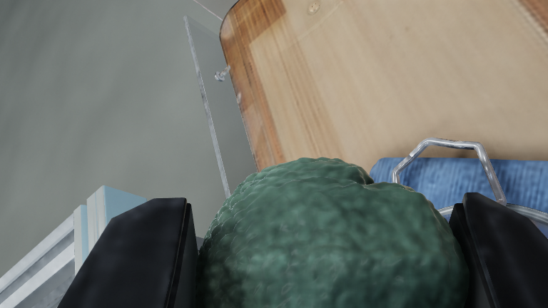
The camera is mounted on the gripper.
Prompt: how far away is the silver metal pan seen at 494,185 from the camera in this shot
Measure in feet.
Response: 0.5 feet

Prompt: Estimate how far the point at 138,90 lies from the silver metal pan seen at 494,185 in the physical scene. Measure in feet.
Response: 4.5 feet

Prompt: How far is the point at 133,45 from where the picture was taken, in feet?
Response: 5.1 feet

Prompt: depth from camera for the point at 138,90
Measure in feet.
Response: 4.7 feet

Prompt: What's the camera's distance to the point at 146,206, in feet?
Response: 0.3 feet

